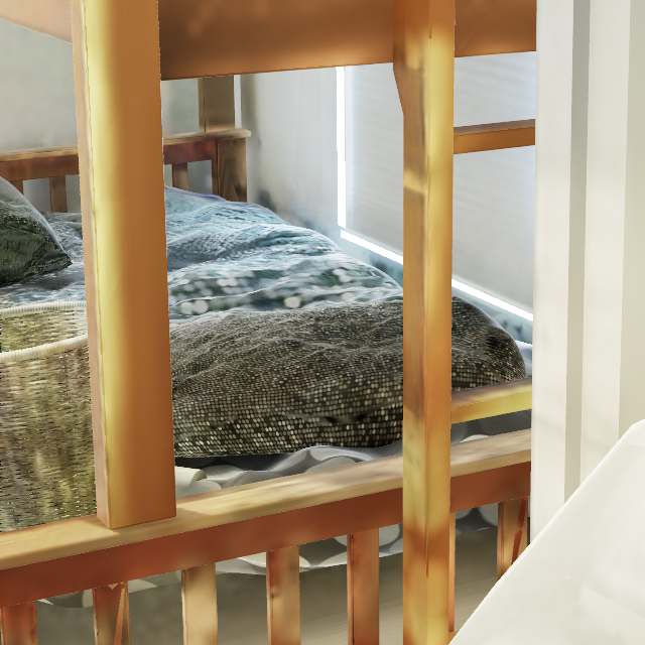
- Pick the nearer of pixel x=91, y=30 and pixel x=45, y=327.
= pixel x=91, y=30
- What's the camera's distance to pixel x=345, y=584? In m, please. Digits only.
= 2.09
- Distance of pixel x=516, y=364 from the lens? In m, please. Digits only.
= 2.32
- What's the camera depth reading for pixel x=325, y=490? In m, please. Digits only.
= 1.78
- What's the depth of pixel x=267, y=427 in this frame? In m, please. Digits only.
= 2.19
